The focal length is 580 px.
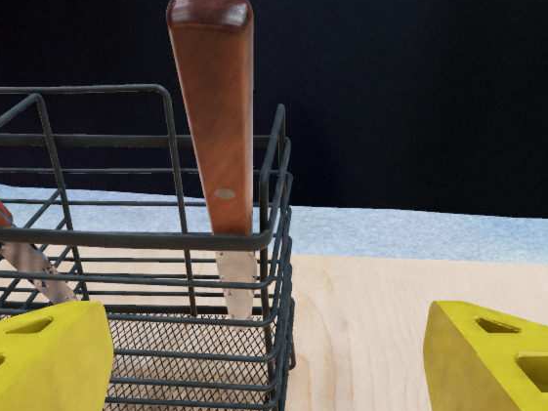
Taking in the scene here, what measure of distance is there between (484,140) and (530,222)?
460 mm

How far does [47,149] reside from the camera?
135.9cm

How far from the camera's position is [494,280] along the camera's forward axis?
1.205ft

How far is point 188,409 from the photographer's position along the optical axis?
290mm

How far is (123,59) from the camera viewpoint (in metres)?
1.205

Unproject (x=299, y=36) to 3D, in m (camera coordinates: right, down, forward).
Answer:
(0.049, -0.322, 1.112)

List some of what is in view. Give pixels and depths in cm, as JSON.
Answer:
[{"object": "black wire utensil holder", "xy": [283, 328], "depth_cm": 24.1}]

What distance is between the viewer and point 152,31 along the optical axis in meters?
1.164

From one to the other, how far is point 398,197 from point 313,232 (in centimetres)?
30.3

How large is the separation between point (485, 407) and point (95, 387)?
61mm

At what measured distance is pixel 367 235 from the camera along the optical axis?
1482mm

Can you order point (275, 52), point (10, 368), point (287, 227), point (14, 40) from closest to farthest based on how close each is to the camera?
point (10, 368) → point (287, 227) → point (275, 52) → point (14, 40)

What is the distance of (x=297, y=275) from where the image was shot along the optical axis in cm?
37.8

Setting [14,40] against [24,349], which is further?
[14,40]

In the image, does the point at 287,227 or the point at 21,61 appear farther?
the point at 21,61

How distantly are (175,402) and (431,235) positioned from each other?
4.342 feet

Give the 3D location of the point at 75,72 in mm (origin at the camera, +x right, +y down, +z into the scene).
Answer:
(-417, -280, 1245)

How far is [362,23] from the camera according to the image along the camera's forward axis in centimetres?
108.0
